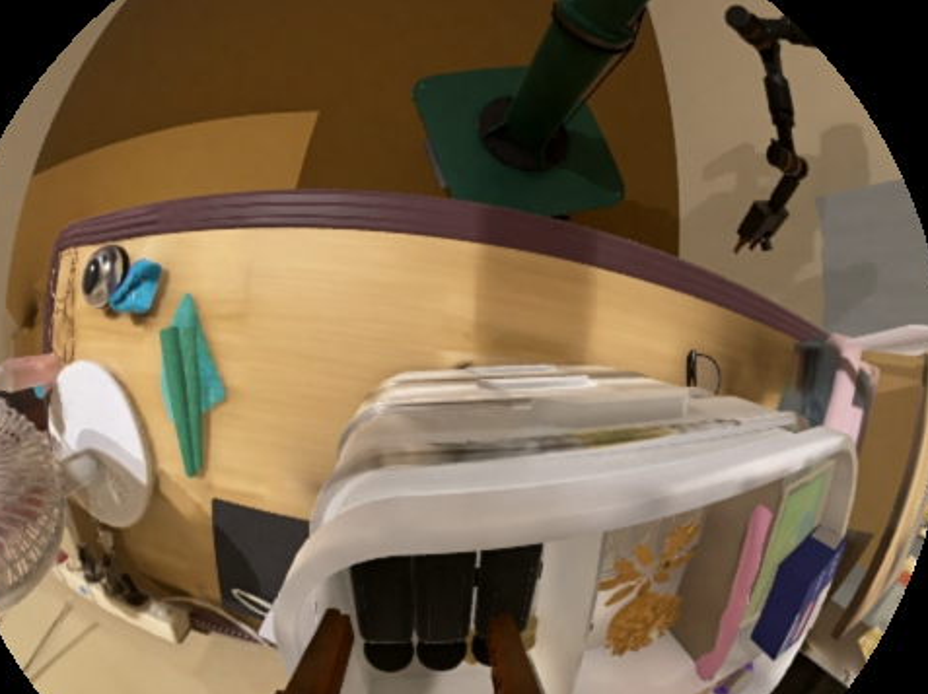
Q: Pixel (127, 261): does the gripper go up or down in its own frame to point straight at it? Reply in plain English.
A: Go up.
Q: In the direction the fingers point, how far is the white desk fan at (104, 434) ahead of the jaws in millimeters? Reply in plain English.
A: Estimated 175 mm.
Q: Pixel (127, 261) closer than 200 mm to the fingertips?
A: no
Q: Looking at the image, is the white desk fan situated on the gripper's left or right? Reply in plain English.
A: Should be left.
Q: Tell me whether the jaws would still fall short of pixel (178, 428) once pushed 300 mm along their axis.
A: no
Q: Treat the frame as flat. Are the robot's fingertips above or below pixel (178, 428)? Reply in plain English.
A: The robot's fingertips appear below pixel (178, 428) in the frame.
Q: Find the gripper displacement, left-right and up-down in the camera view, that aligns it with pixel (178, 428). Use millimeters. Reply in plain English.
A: Correction is 247 mm left and 6 mm up.
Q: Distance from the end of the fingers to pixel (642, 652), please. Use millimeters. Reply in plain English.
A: Around 121 mm, I'd say.
